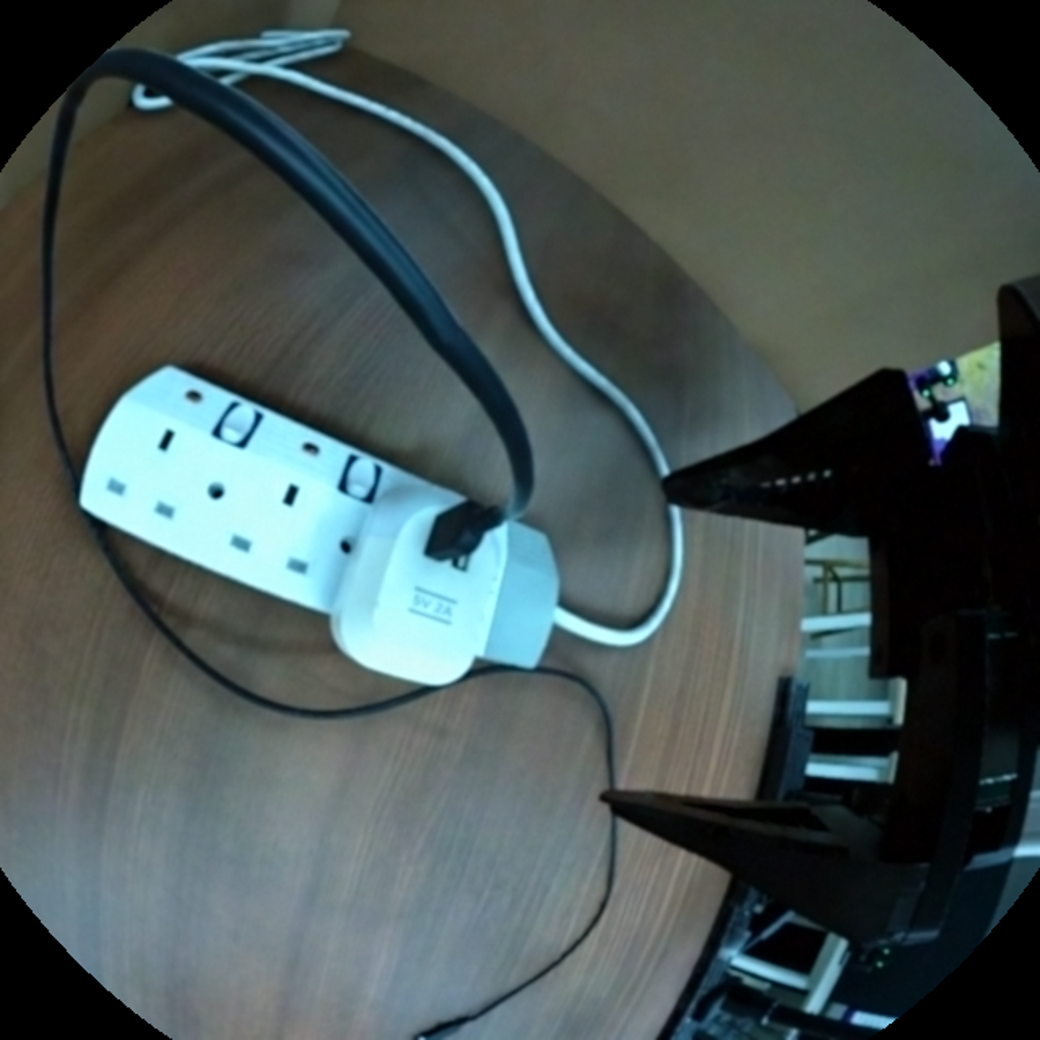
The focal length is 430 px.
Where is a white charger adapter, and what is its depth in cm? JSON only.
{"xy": [385, 613], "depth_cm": 12.2}
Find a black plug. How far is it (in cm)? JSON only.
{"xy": [468, 527], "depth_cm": 10.9}
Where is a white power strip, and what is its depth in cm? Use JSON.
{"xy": [293, 538], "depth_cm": 14.0}
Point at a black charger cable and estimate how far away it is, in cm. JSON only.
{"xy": [319, 192], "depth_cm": 2.3}
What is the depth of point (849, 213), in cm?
27.0
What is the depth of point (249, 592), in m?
0.15
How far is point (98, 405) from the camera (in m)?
0.12
